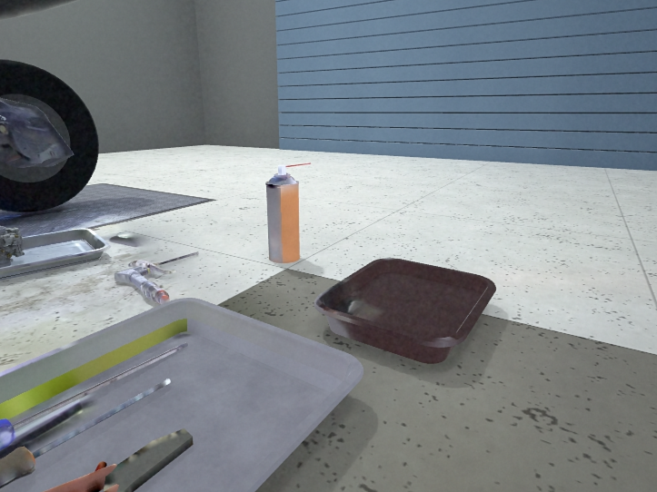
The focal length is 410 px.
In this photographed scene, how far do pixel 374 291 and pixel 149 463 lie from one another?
401 mm

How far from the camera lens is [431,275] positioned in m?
0.701

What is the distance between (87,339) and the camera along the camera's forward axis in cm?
46.7

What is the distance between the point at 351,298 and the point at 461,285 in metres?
0.187

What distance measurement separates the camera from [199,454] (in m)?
0.365

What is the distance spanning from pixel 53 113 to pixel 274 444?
4.233 feet

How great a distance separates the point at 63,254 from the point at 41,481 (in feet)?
2.135

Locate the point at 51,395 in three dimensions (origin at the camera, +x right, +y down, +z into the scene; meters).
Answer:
(-0.294, 0.158, 0.432)

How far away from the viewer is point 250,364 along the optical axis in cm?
49.6

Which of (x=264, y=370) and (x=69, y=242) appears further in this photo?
(x=69, y=242)

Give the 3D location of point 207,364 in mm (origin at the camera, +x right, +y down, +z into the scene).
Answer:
(-146, 143, 495)

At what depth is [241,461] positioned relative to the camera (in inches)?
14.11

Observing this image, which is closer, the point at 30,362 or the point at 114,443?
the point at 114,443

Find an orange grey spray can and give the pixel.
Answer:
(285, 221)

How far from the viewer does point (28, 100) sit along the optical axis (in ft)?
3.813

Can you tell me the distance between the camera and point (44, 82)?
1.161 metres

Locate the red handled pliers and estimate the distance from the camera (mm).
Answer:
[121,486], 320 mm

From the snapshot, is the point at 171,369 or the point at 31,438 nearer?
the point at 31,438

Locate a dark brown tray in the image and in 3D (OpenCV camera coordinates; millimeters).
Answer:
(413, 303), at (127, 87, 618)

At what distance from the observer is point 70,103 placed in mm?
1229
